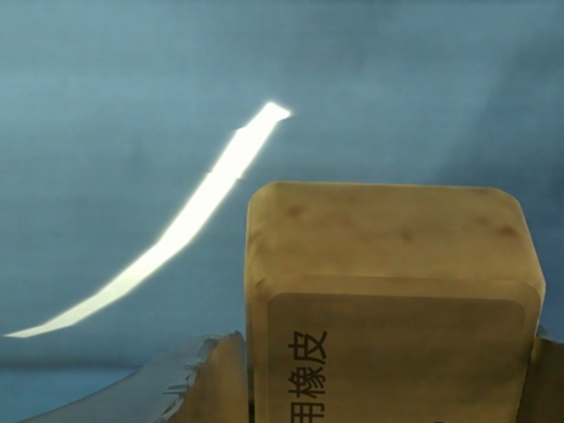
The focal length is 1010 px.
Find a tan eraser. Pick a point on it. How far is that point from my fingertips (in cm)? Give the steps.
Where the fingertips would meet: at (374, 300), depth ~ 9.1 cm
Tan eraser: at (339, 330), depth ~ 7.6 cm
Ahead = object depth - fingertip depth = 7.6 - 9.1 = -1.5 cm
Right of the fingertips ~ -0.4 cm
Down from the fingertips ~ 0.1 cm
Total distance = sqrt(ahead**2 + right**2 + down**2) = sqrt((-1.5)**2 + (-0.4)**2 + 0.1**2) = 1.6 cm
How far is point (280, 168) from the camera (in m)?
0.146
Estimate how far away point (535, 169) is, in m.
0.145
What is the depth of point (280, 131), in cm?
14.4
